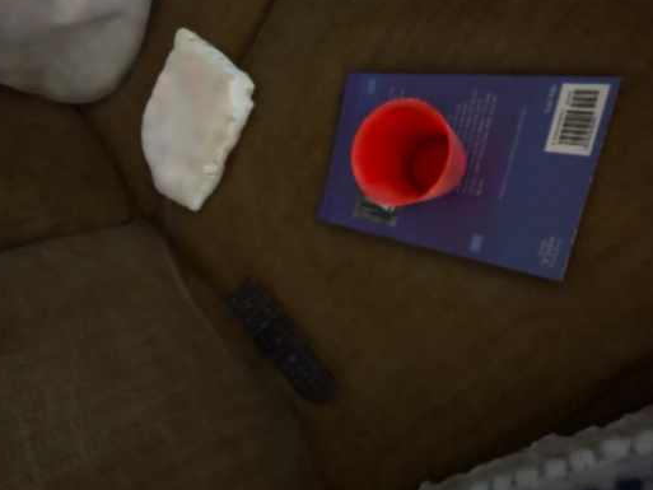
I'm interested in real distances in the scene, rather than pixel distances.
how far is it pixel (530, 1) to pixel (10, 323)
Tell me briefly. approx 55.0 centimetres
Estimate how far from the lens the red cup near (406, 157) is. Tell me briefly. Roughly 40.9 centimetres.
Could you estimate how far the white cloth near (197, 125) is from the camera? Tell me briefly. The depth is 53.7 centimetres.
